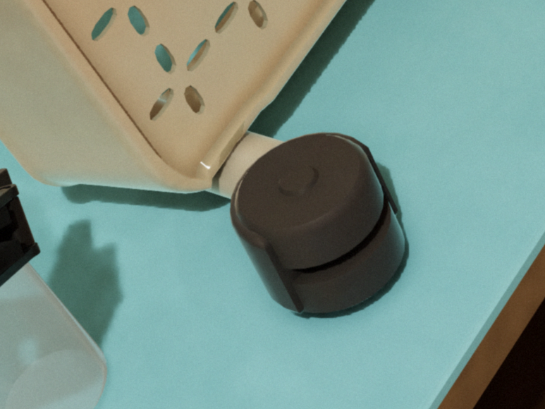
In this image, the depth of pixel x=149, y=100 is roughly 65.2 cm.
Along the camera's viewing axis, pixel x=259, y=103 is 67.7 cm out.
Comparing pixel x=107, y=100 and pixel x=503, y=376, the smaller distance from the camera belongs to pixel x=107, y=100.
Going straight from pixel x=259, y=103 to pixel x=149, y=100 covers 3.8 cm.
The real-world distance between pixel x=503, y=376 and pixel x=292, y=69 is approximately 12.1 cm.
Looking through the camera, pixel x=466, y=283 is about 64.1 cm away.
